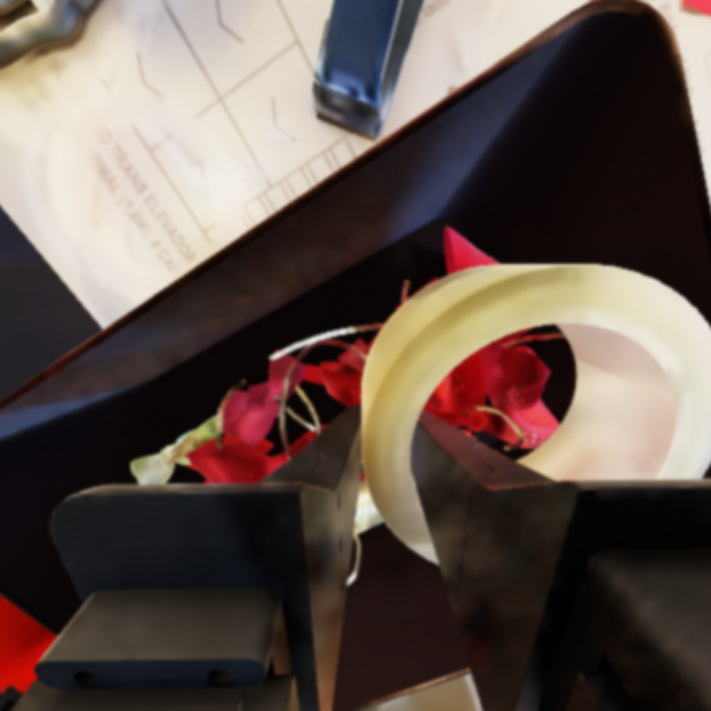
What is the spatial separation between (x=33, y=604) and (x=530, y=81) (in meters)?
0.25

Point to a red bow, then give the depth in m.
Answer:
(527,370), 0.163 m

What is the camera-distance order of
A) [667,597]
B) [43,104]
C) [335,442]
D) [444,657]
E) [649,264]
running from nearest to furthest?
1. [667,597]
2. [335,442]
3. [649,264]
4. [444,657]
5. [43,104]

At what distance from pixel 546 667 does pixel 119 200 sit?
253 mm

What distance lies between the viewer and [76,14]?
0.15 meters

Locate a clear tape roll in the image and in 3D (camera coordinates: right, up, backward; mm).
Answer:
(655,381), at (88, -8, -86)

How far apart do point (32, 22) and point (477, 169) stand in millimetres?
217

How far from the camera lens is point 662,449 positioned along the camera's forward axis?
0.09 meters

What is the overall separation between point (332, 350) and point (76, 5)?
205 millimetres

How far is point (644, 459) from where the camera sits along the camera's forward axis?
0.307ft

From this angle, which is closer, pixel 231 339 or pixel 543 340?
pixel 543 340

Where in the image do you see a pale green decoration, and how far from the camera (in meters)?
(154, 466), 0.182 meters

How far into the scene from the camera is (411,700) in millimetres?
360

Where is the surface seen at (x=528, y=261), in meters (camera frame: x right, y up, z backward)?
(0.083, 0.044, -0.143)

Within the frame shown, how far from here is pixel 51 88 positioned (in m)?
0.16

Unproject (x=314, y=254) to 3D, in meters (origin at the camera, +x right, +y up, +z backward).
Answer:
(-0.017, 0.041, -0.125)

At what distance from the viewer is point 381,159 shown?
76 millimetres

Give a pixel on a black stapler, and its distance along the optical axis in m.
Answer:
(360,76), 0.131 m

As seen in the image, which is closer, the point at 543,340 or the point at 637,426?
the point at 637,426

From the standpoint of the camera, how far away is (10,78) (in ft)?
0.54

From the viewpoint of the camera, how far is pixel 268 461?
0.569 feet
